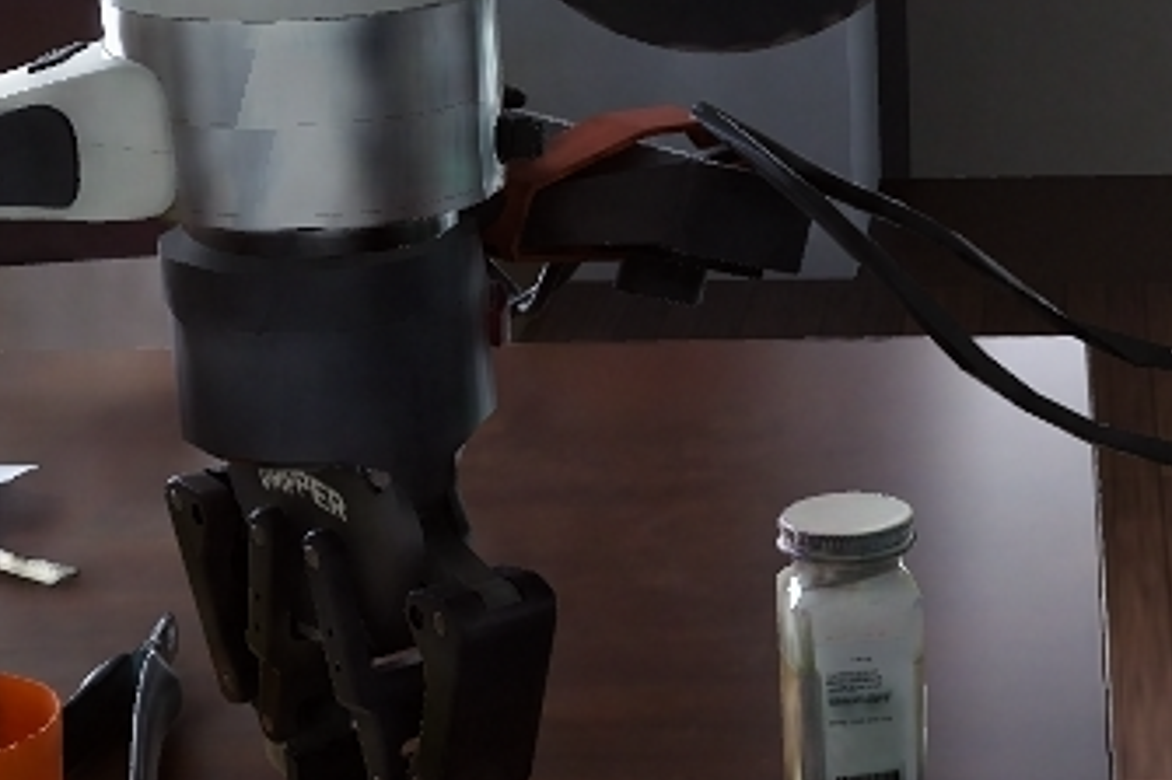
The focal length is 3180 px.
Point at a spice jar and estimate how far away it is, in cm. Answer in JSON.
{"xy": [876, 757], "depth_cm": 102.5}
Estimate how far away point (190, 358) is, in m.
0.721
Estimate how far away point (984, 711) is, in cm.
113.4
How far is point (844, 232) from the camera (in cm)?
70.7
